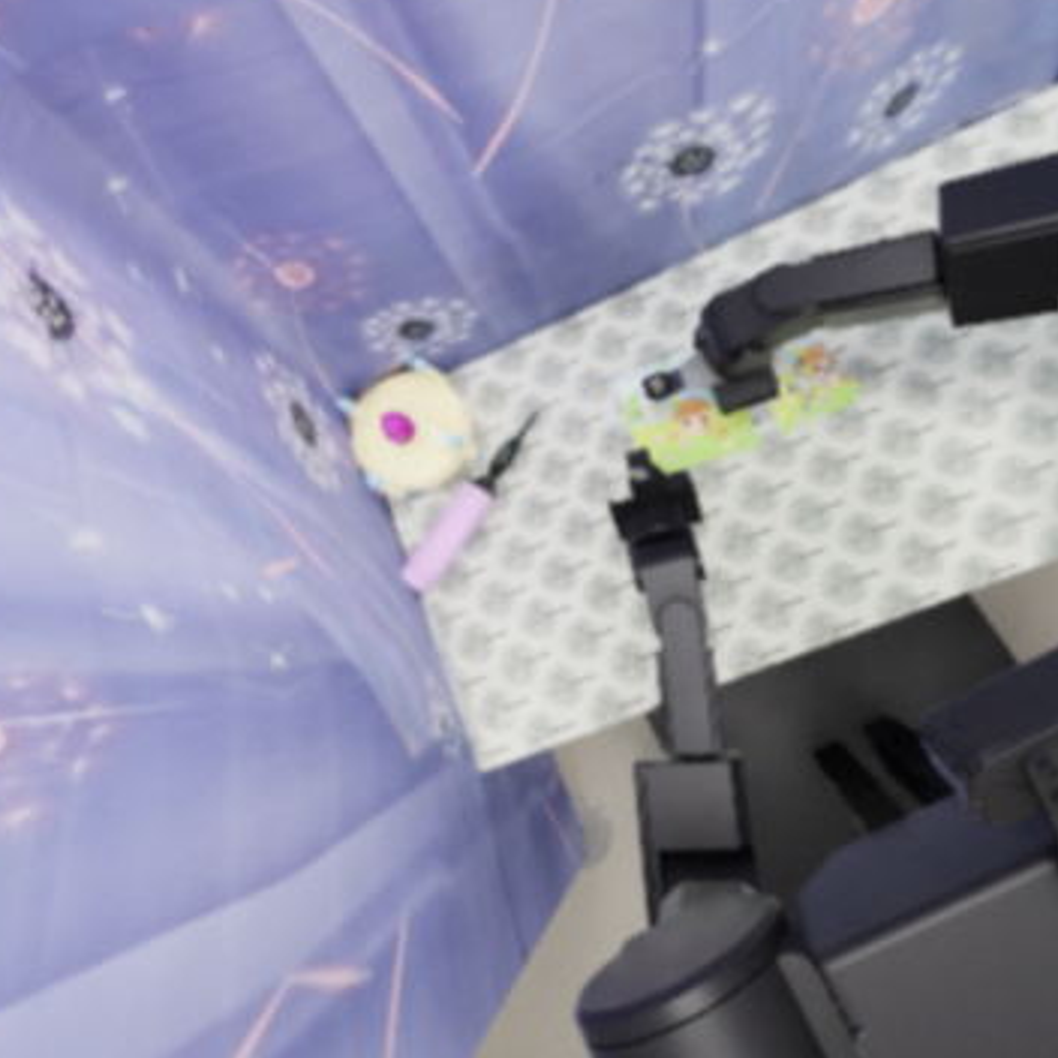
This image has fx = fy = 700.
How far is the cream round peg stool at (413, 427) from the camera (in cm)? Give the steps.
True span ≈ 16.3 cm
Edges: (357, 458), (462, 402)
Span in pixels = √((462 − 357)² + (458 − 402)²) = 119 px
Depth = focal length × true span ÷ span in pixels = 700 × 16.3 ÷ 119 = 95.9 cm
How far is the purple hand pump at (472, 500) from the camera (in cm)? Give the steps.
True span ≈ 27.7 cm
Edges: (412, 585), (536, 412)
Span in pixels = √((536 − 412)² + (585 − 412)²) = 213 px
Depth = focal length × true span ÷ span in pixels = 700 × 27.7 ÷ 213 = 91.0 cm
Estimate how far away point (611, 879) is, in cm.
147.6
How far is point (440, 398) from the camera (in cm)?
92.9
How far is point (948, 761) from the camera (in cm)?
26.9
